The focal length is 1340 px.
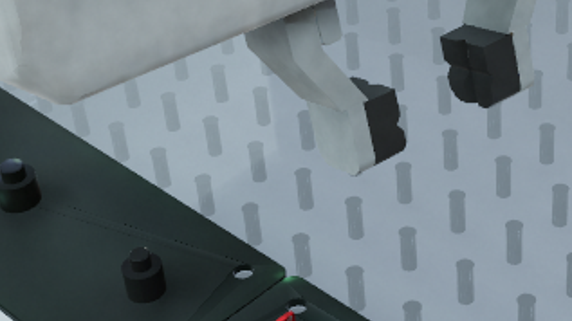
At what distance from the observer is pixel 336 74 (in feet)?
1.00

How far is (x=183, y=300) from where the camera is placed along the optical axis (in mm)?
425

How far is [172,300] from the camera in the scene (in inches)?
16.74

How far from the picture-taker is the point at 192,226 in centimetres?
45.3

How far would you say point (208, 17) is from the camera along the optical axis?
274mm

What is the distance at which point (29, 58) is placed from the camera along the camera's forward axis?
25.7 centimetres

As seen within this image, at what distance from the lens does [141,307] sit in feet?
1.39

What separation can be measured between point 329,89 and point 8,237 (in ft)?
0.62

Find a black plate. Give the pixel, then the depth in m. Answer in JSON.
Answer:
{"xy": [33, 201], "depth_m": 0.468}

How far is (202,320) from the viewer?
417mm

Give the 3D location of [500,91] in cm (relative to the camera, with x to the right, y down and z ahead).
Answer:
(5.4, -1.7, 33.3)

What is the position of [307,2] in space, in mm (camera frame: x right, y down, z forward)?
(5, -34, 288)
